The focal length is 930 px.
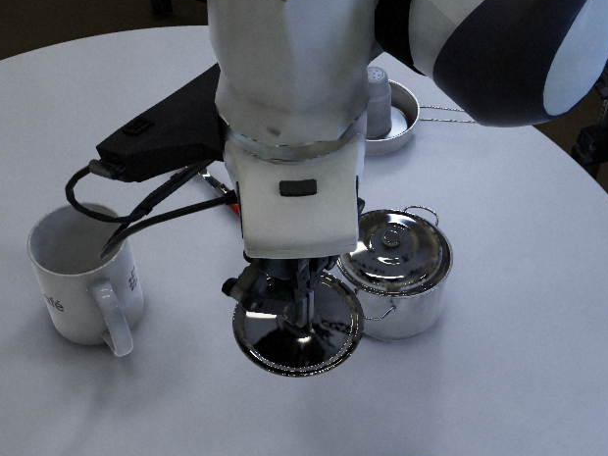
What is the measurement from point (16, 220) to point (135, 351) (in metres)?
0.202

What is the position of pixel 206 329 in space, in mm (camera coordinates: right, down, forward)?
(-86, 89, 820)

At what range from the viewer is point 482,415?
0.762m

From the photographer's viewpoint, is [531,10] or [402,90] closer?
[531,10]

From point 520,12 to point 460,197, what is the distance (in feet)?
1.605

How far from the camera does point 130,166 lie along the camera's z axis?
22.27 inches

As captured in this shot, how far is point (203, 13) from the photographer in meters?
2.318

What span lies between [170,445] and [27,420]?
0.121 m

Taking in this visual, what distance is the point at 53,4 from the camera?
7.694 ft

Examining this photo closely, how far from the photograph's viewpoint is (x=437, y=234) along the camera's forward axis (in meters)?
0.798

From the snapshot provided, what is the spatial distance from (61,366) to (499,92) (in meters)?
0.489

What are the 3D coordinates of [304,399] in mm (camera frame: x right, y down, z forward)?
(0, 142, 773)

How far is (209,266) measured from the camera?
2.841ft

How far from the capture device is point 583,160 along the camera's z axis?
981mm

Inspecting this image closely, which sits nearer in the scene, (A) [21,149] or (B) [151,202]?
(B) [151,202]

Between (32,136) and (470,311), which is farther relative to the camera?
(32,136)

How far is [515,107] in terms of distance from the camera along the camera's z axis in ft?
1.533
